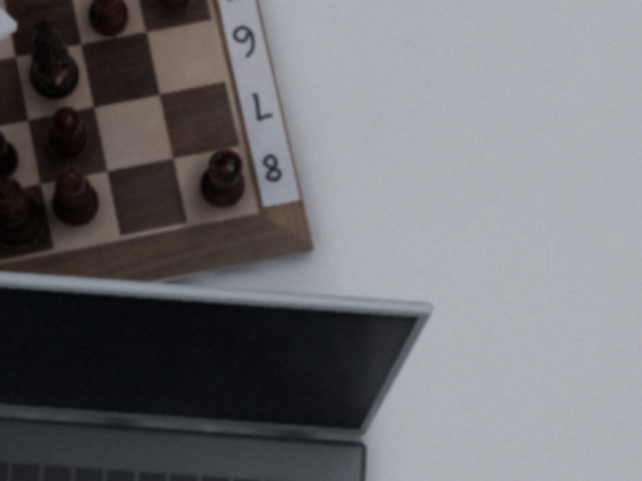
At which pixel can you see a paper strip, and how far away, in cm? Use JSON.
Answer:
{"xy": [272, 130], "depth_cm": 104.5}

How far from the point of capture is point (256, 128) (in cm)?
104.4

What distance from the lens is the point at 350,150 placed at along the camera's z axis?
1062 millimetres

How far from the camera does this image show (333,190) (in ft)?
3.46

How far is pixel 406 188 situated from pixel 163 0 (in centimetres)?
18.3

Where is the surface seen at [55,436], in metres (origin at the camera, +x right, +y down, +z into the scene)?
(-0.151, 0.111, 0.996)

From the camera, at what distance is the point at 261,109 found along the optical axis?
1.05 meters

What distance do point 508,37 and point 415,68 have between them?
61mm

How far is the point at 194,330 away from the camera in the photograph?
2.732 feet

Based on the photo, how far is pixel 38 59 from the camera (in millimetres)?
974

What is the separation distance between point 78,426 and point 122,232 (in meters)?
0.12

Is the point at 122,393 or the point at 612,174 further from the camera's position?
the point at 612,174

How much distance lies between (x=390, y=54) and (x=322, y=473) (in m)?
0.26

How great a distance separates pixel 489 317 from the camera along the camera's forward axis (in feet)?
3.44

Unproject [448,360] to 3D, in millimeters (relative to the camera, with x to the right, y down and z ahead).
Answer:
(75, 70, 1041)

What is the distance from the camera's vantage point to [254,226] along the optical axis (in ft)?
3.39
